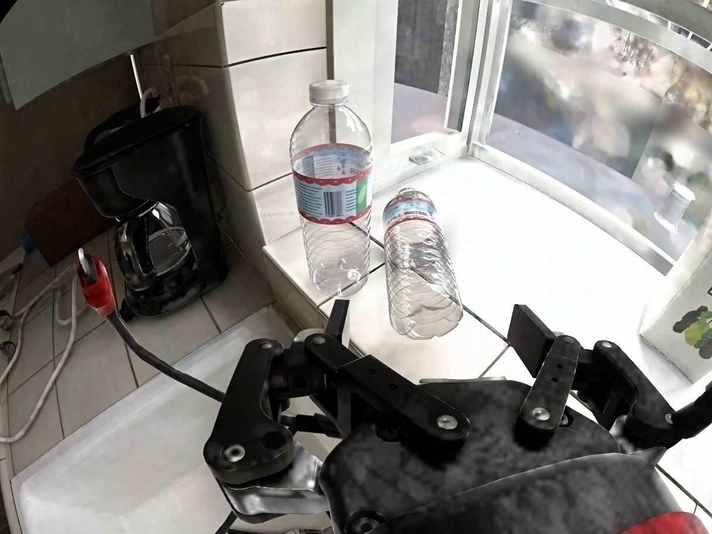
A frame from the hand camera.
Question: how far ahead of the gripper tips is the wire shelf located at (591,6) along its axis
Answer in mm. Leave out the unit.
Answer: 147

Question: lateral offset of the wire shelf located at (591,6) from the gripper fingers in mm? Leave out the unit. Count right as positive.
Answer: 226

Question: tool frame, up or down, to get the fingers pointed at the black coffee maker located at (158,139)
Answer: up

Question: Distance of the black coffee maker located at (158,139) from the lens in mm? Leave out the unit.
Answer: 254

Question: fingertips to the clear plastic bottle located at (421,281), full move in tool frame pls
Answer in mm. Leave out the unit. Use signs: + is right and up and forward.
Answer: [8, -12, 77]

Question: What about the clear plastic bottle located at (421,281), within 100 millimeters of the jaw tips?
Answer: Yep.

